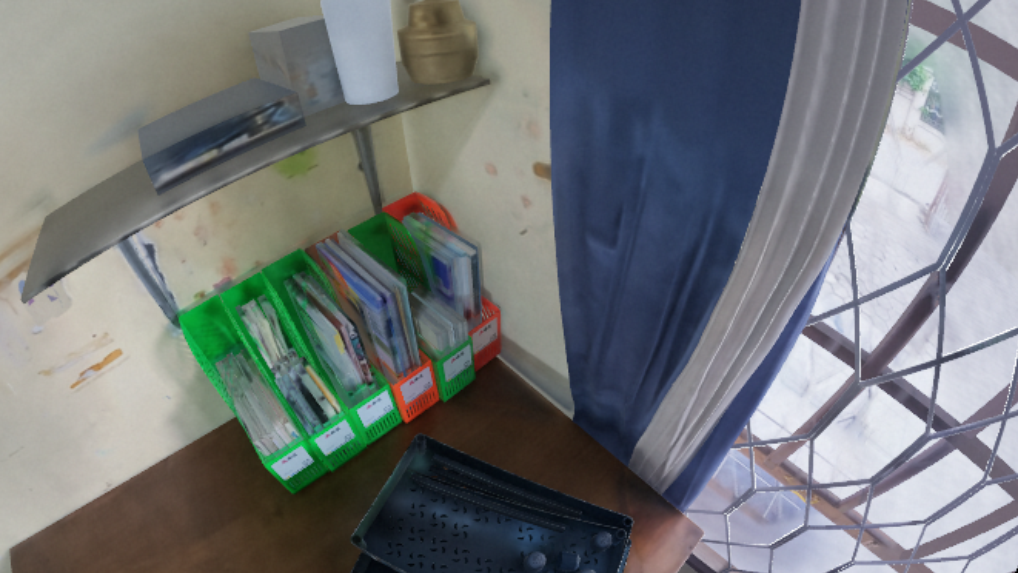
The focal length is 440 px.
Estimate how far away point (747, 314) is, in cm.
37.3
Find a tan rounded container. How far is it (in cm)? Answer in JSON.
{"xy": [431, 33], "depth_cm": 54.1}
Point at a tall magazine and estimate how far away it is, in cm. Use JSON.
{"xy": [345, 274], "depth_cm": 77.5}
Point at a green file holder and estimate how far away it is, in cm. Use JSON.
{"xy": [370, 419], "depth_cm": 83.7}
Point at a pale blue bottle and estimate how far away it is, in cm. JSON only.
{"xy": [367, 57], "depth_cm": 51.6}
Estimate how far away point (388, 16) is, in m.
0.505
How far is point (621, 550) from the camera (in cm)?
56.4
